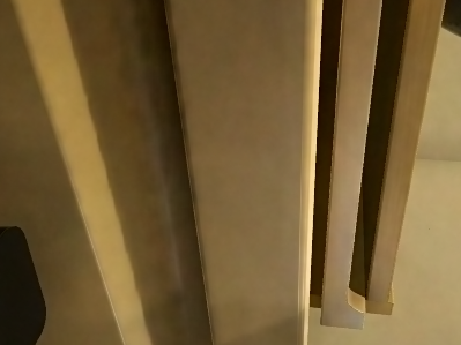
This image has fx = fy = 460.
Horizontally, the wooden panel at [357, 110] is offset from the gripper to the right.
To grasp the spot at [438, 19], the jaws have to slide right.
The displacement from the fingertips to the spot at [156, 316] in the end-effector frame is 3.2 cm to the left, 3.5 cm down and 1.1 cm forward.
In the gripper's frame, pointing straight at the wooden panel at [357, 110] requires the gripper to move down.
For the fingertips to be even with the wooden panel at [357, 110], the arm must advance 20.3 cm.
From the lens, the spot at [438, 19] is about 27.8 cm away.
